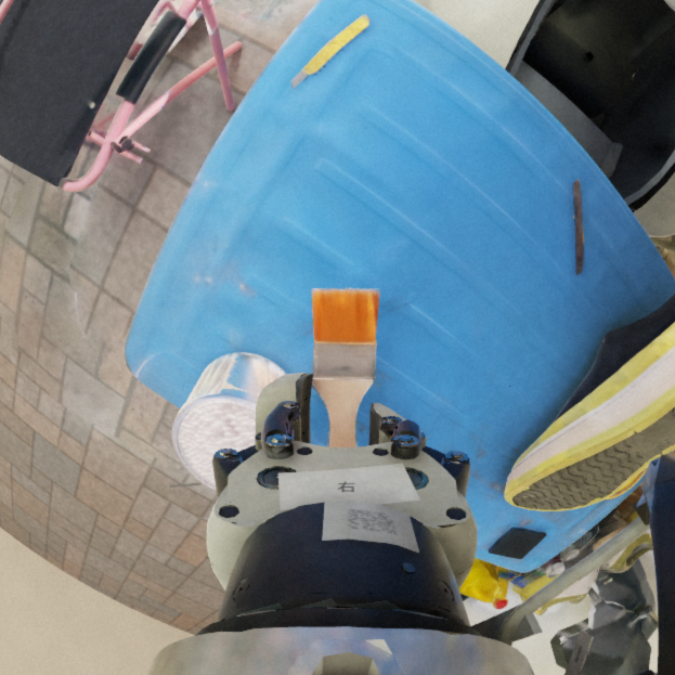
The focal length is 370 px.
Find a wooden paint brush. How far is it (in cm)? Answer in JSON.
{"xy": [345, 393], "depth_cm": 19.5}
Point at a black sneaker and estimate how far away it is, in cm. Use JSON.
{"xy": [599, 451], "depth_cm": 22.6}
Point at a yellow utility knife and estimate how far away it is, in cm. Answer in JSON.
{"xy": [357, 29], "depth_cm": 18.9}
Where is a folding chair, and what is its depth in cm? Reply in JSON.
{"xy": [73, 27], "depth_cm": 32.0}
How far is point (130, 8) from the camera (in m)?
0.324
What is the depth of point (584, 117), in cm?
42.6
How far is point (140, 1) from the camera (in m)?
0.321
